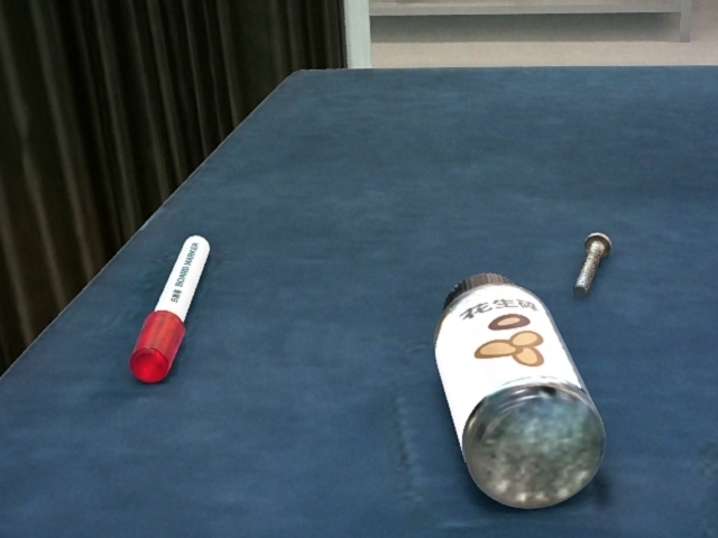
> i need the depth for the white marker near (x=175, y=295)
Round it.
26 in, roughly.
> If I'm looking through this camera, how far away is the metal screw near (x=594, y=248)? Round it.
It's about 27 in away.
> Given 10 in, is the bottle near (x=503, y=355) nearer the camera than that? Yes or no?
No.
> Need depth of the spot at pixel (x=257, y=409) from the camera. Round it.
It's about 23 in away.
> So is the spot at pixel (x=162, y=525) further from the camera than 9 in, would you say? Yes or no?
Yes.
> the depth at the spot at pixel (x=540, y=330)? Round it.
Approximately 21 in.
